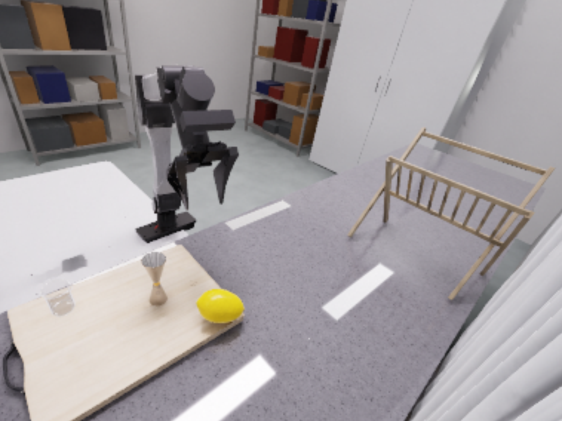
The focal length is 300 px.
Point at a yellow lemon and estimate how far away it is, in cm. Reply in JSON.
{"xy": [224, 310], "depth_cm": 56.6}
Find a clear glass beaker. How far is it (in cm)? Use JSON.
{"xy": [60, 292], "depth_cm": 59.2}
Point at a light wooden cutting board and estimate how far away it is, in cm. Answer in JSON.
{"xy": [116, 329], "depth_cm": 56.8}
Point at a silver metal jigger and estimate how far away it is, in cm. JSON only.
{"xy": [157, 297], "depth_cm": 61.3}
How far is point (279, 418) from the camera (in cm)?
48.9
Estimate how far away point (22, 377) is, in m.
0.501
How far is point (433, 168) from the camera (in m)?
1.463
